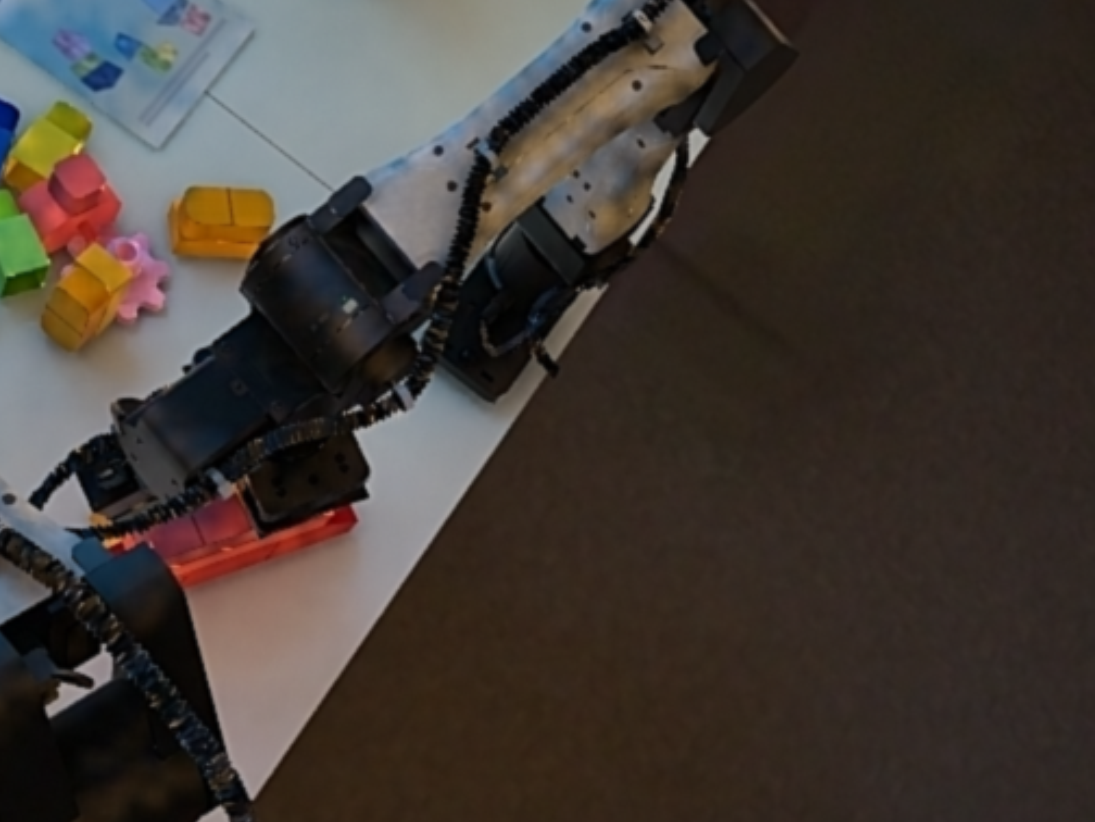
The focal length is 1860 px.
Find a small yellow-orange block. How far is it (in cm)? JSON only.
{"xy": [192, 216], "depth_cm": 119.9}
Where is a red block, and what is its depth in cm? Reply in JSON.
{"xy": [87, 196], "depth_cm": 115.6}
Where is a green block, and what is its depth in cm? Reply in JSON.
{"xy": [14, 233], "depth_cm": 115.5}
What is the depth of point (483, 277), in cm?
129.7
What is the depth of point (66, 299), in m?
1.126
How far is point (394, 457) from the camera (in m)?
1.238
